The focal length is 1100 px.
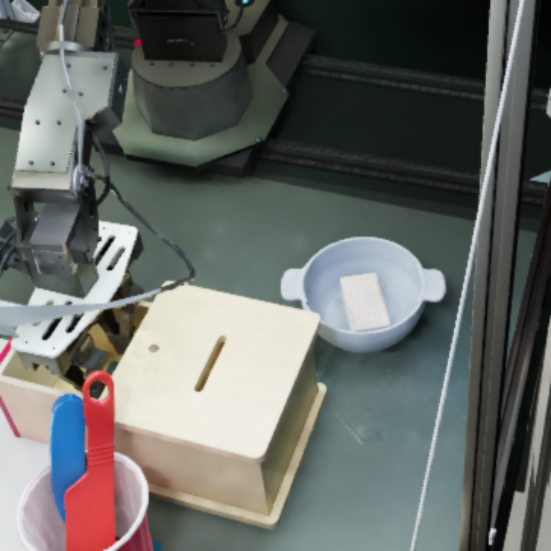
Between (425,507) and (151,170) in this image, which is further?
(151,170)

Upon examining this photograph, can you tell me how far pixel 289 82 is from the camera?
130.1 cm

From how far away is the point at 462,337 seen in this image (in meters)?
1.061

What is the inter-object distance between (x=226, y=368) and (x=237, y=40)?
460mm

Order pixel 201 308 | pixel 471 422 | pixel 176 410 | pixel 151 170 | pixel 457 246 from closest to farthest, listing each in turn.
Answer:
pixel 471 422 < pixel 176 410 < pixel 201 308 < pixel 457 246 < pixel 151 170

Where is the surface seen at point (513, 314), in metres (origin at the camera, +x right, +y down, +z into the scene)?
(0.232, 0.038, 1.073)

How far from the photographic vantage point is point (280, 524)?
0.950m

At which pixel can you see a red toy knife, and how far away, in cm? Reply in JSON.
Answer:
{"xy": [87, 533], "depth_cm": 88.3}

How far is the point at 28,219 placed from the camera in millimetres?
859

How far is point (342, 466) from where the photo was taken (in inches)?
38.60

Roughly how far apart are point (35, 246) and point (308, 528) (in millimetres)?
331

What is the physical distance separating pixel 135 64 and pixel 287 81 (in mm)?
188

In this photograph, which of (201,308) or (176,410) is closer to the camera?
(176,410)

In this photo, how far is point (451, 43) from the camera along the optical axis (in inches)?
50.21

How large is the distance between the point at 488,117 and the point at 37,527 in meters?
0.529

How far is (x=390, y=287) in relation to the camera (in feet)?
3.610

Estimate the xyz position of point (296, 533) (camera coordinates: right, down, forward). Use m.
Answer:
(0.018, 0.215, 0.943)

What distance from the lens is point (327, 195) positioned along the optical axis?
120.3 cm
